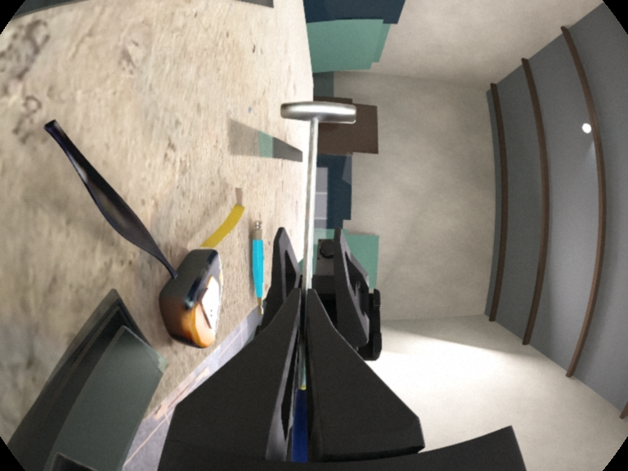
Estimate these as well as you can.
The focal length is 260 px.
Which object has the greater depth, the orange tape measure @ (192, 298) or point (185, 234)?
(A) the orange tape measure @ (192, 298) (B) point (185, 234)
=> B
How much depth separates point (164, 262) from point (186, 87)?
(A) 30 mm (B) 65 mm (C) 142 mm (D) 14 mm
=> A
What is the depth value of point (126, 181)?
(A) 133 mm (B) 75 mm (C) 237 mm (D) 422 mm
=> A
How far from the camera would you say point (141, 293) is?
(A) 93 mm (B) 152 mm
=> B
Distance of point (329, 118) from the lens?
(A) 20 mm (B) 119 mm (C) 36 mm (D) 66 mm
=> B
